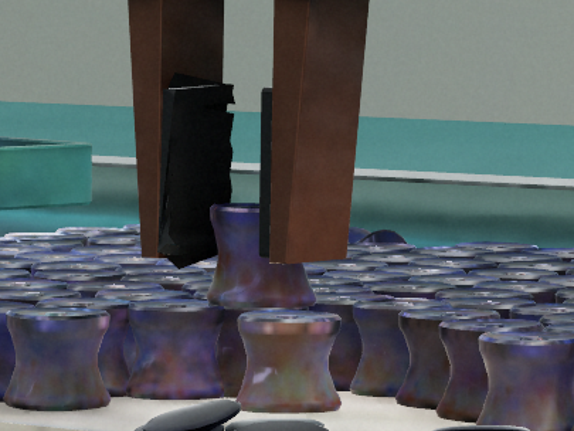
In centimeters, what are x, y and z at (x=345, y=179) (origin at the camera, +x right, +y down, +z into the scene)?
(1.2, -0.8, 96.1)

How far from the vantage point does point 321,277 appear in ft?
3.654

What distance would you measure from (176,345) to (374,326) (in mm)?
46

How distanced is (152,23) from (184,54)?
0.040 feet

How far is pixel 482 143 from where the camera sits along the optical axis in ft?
7.044

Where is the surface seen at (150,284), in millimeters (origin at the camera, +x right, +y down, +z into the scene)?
(-33, 16, 1088)

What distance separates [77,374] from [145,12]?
94 mm

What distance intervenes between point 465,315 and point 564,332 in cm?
4.6

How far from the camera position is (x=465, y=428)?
85.9cm

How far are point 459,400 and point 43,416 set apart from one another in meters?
0.091

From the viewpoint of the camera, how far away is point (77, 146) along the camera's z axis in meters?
1.403

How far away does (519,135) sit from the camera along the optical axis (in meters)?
2.226

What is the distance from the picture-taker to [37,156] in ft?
4.563

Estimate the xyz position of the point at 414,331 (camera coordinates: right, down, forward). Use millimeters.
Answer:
(29, 26, 1016)

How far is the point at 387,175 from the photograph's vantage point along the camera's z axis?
1.884 meters

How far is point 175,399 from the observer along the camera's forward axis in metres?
1.026

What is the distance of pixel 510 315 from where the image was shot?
3.389ft
